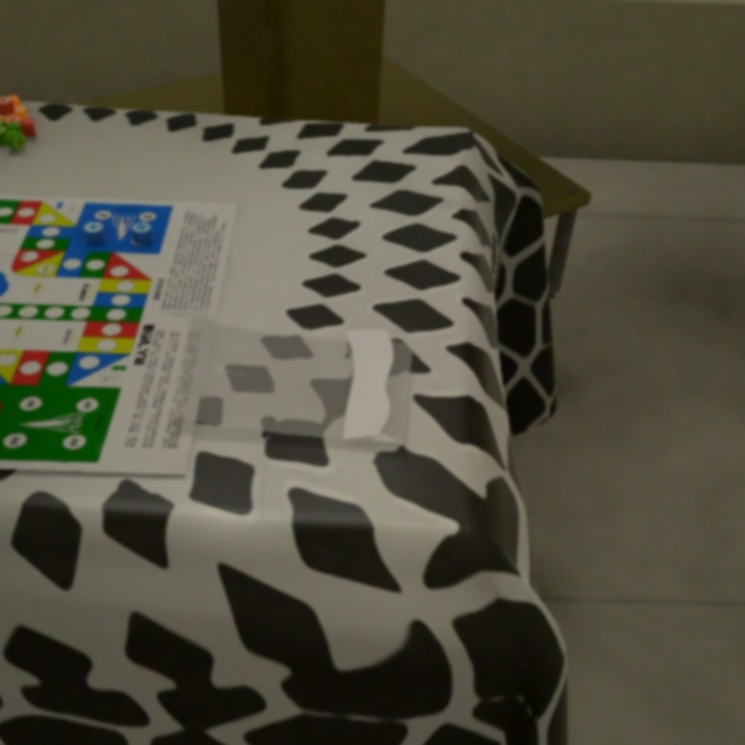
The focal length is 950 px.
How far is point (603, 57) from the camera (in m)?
1.622
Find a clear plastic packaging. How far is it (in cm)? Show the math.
Location: (235, 371)
Opposite edges: (180, 360), (351, 388)
Span in pixels = sqrt((351 - 180)**2 + (388 - 360)**2) = 173 px
Physical span ~ 8.6 cm
Depth = focal length * physical span / span in pixels = 950 * 8.6 / 173 = 47.2 cm
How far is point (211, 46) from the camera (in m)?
1.611
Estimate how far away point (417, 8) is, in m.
1.567
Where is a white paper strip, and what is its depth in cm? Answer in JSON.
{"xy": [366, 411], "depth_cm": 44.6}
